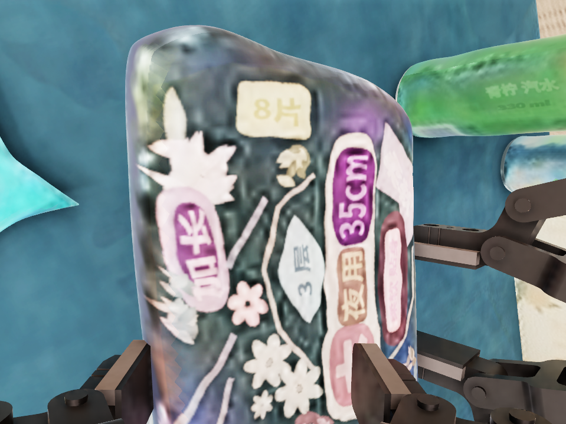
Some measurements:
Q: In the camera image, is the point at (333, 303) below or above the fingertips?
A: above
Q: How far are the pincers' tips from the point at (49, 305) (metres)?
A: 0.149
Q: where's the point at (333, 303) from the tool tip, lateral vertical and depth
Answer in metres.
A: right 0.027 / up 0.020 / forward 0.010
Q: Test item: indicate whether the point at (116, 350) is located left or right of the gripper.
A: left
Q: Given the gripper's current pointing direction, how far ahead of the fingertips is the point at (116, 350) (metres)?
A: 0.116
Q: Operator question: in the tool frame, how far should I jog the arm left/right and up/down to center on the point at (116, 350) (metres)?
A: left 0.082 / down 0.040
